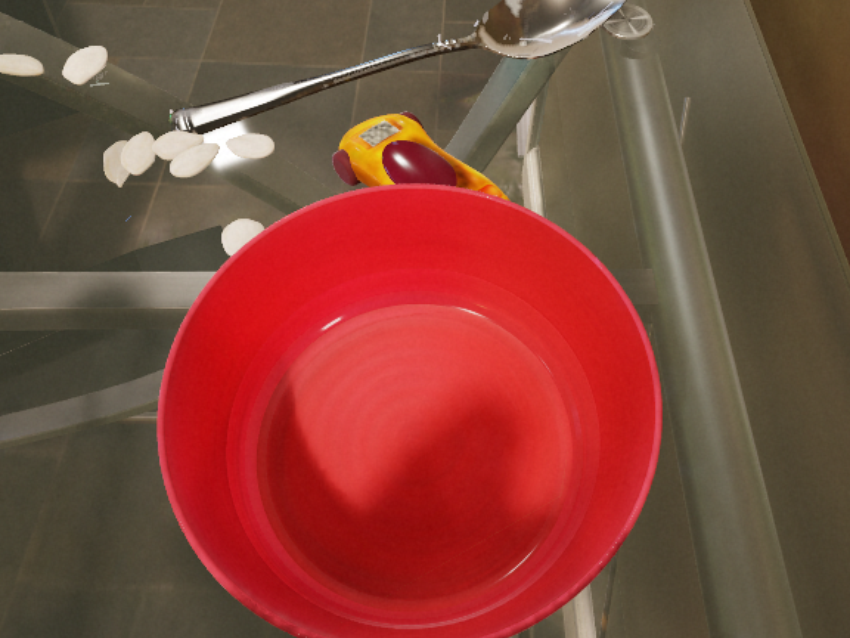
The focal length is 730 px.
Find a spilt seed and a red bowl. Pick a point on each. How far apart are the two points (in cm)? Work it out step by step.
Spilt seed: at (177, 142), depth ≈ 27.5 cm
Red bowl: at (412, 328), depth ≈ 23.5 cm
Difference across the image ≈ 11.3 cm
Depth difference = 27.5 - 23.5 = 4.0 cm
Distance = √(difference across the image² + depth difference²) = √(11.3² + 4.0²) = 12.0 cm
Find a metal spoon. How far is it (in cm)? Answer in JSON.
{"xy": [557, 24], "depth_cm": 32.5}
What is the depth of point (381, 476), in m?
0.208
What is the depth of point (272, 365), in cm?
22.0
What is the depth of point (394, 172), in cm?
25.5
